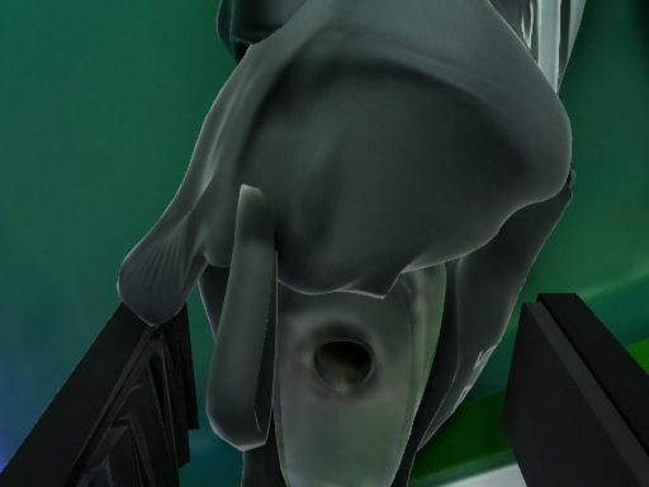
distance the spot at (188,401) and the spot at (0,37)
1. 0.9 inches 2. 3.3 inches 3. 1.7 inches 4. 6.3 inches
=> 4
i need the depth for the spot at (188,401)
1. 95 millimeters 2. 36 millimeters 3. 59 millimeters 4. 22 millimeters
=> 1
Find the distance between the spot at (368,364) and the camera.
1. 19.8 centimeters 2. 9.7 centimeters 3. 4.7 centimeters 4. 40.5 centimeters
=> 2
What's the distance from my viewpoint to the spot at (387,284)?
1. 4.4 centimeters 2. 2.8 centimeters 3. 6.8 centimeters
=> 3
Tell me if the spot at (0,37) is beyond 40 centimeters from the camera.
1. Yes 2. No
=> 2
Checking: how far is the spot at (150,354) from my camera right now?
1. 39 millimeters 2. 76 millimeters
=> 2
